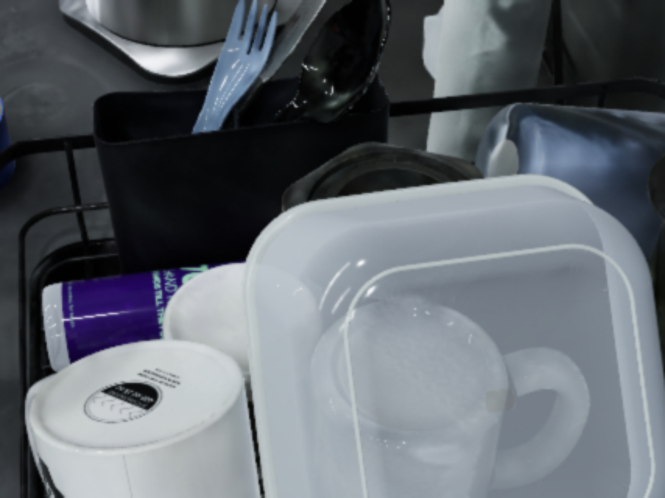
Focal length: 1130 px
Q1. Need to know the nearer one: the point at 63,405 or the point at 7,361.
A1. point at 63,405

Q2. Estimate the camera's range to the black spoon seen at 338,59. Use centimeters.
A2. 58.1

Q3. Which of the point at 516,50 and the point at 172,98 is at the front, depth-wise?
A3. point at 172,98

